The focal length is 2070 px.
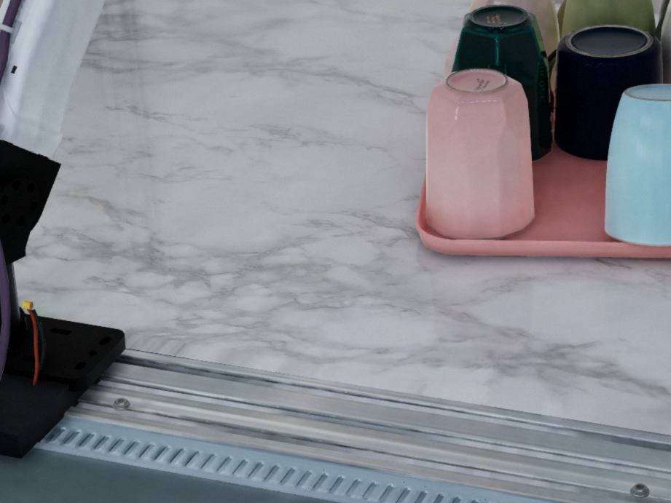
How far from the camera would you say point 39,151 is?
4.514ft

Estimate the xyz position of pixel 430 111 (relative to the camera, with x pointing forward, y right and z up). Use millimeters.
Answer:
(1537, 70, 104)

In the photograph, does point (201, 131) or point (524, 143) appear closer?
point (524, 143)

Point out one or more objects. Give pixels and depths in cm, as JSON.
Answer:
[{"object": "pink mug", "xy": [458, 190], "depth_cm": 153.4}]

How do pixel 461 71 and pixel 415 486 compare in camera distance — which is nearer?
pixel 415 486

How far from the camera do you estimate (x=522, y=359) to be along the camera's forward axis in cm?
139.9

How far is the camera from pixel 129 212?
163.3cm

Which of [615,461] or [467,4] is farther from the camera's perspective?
[467,4]

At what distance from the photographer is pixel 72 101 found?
6.024ft

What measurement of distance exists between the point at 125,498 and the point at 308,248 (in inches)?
13.40

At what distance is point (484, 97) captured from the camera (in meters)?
1.511

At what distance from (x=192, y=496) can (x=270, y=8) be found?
0.834m

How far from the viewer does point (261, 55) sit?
1.907 m

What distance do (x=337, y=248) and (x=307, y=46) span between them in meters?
0.408

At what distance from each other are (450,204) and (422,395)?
0.724 ft

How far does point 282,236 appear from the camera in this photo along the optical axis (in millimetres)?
1581

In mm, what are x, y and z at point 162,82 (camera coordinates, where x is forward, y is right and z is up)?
(1863, -155, 152)

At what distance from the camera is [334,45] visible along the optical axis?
1.919m
